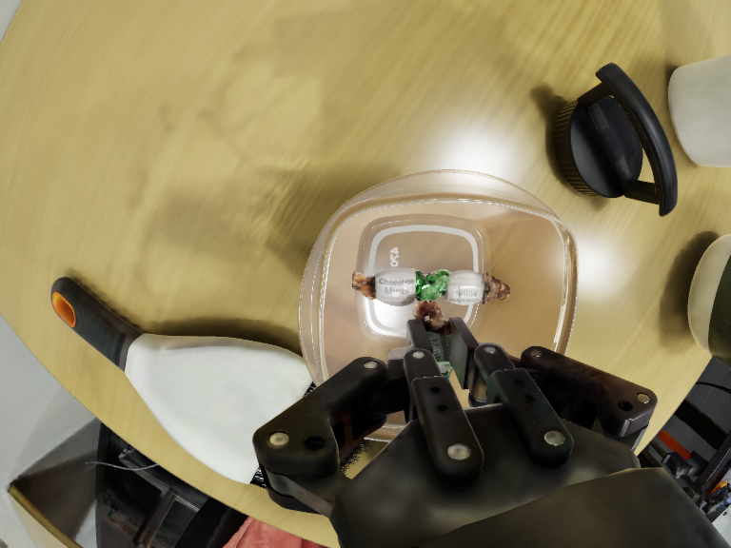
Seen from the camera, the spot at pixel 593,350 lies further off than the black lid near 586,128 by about 6 cm.
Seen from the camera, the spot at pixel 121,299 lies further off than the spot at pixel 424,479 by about 14 cm.
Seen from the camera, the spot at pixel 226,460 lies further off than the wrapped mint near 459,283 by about 3 cm.
